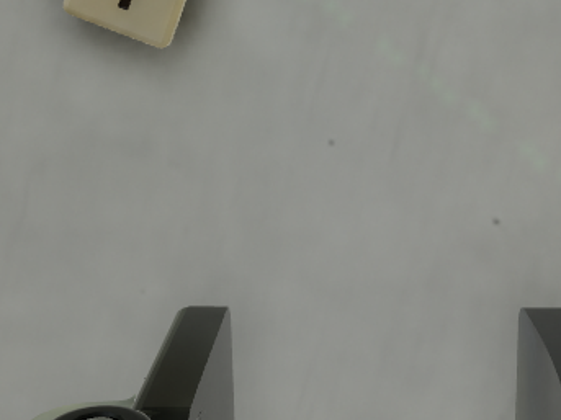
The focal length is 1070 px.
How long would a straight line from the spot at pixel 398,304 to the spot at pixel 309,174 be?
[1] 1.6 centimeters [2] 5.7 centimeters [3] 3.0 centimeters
3

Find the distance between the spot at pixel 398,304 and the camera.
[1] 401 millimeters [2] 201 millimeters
2

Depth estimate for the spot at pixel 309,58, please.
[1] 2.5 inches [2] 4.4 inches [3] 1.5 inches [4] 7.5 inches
4

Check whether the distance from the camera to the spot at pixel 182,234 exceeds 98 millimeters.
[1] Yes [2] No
1

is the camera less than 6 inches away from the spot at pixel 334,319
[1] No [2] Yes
1

